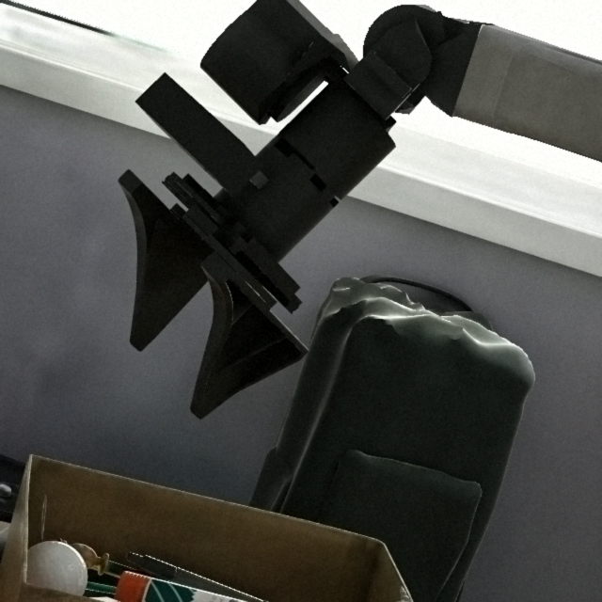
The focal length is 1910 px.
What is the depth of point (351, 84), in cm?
112.7
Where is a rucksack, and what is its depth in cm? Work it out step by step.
Position in the image: (414, 446)
Edges: (291, 395), (504, 473)
Size in the image = √((504 − 291)² + (473 − 395)²) = 227 px
True size ≈ 32.4 cm
Distance = focal length × true size ÷ size in the image = 1910 × 32.4 ÷ 227 = 272.6 cm
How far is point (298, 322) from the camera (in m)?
2.936
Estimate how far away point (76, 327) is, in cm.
303.9
